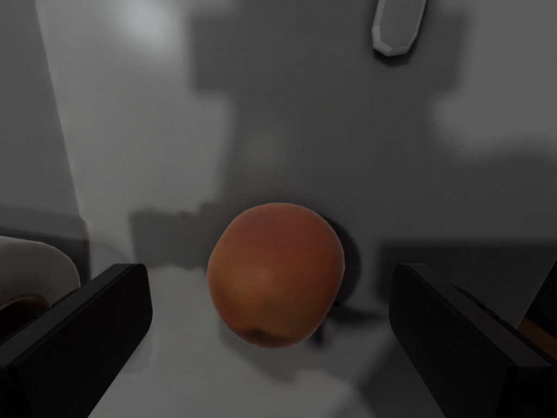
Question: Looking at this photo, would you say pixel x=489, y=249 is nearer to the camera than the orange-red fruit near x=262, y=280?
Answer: No.

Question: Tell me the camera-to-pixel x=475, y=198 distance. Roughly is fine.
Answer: 11 centimetres.

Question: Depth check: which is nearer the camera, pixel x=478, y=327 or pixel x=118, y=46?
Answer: Pixel x=478, y=327.

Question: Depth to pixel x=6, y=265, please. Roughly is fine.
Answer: 8 centimetres.

